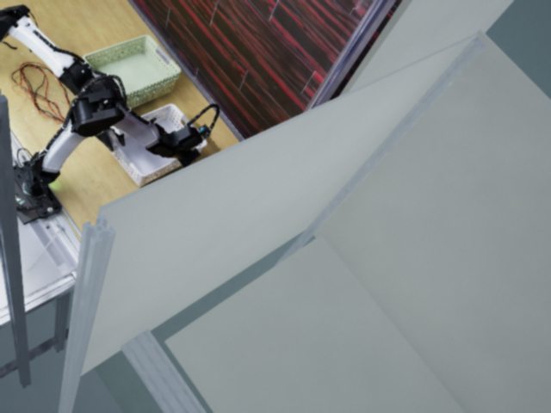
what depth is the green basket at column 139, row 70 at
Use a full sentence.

Seen from the camera, the green basket at column 139, row 70 lies at a depth of 1.98 m.

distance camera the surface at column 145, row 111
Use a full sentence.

Seen from the camera, the surface at column 145, row 111 lies at a depth of 1.94 m.

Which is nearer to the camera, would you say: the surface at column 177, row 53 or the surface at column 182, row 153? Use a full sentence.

Between the surface at column 177, row 53 and the surface at column 182, row 153, the one closer to the camera is the surface at column 182, row 153.

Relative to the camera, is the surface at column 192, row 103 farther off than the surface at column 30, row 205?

yes

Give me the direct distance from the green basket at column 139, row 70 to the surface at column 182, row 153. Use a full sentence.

The direct distance between the green basket at column 139, row 70 and the surface at column 182, row 153 works out to 0.50 m.

